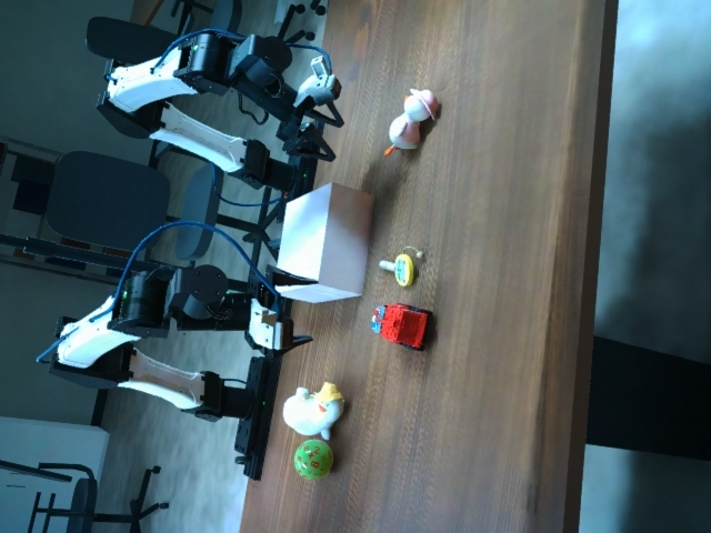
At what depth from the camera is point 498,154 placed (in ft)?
3.106

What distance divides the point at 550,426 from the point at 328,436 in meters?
0.499

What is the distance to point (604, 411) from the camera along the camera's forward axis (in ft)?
3.824

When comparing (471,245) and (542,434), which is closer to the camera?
(542,434)

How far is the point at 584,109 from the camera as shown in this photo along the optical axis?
82.1 centimetres

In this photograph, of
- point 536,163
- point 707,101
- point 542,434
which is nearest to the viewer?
point 542,434

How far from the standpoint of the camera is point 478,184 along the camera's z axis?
971 millimetres

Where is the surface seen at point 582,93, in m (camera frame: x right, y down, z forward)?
(0.284, -0.216, 0.831)

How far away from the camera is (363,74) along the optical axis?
1386mm

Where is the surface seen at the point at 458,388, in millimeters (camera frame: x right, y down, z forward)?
(141, 166, 908)

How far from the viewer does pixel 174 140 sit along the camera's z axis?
4.227ft

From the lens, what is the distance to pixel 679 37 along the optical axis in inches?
64.12

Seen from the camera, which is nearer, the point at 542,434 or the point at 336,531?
the point at 542,434

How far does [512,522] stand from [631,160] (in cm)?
117.7

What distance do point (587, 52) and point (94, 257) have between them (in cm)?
96.6

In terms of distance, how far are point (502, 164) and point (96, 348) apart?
0.662m

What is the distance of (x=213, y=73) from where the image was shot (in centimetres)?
103.0
